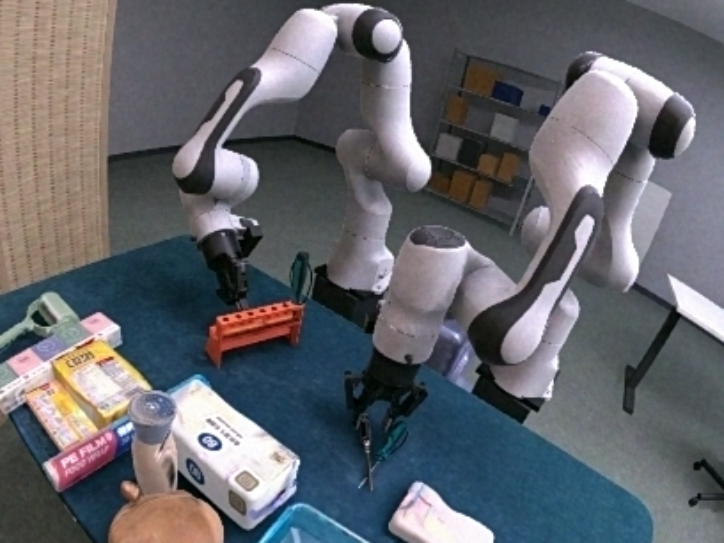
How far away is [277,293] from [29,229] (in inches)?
35.31

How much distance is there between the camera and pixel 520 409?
887 millimetres

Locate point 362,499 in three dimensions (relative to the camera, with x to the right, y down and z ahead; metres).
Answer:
(0.008, 0.332, 0.586)

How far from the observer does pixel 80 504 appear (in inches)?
17.26

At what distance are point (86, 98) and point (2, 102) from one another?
1.019ft

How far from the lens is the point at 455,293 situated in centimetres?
58.0

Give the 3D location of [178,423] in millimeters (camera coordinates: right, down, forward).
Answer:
(-241, 198, 519)

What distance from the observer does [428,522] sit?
0.540 meters

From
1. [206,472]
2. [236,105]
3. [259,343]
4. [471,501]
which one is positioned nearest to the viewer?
[206,472]

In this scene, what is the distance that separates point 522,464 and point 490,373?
0.246 meters

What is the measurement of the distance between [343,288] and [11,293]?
825 mm

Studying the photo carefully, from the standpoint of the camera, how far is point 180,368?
731mm

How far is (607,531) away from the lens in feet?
2.009

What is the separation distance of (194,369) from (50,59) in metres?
1.075

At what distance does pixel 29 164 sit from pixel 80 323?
759 mm

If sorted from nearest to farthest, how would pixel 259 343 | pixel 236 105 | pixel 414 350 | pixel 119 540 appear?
pixel 119 540 → pixel 414 350 → pixel 236 105 → pixel 259 343

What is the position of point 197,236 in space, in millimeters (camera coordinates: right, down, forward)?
(-314, -72, 807)

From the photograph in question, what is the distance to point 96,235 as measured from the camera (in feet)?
4.707

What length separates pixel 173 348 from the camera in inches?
30.38

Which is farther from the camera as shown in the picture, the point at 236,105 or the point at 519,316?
the point at 236,105

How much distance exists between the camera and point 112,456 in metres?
0.504

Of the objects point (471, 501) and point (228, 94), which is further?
point (228, 94)
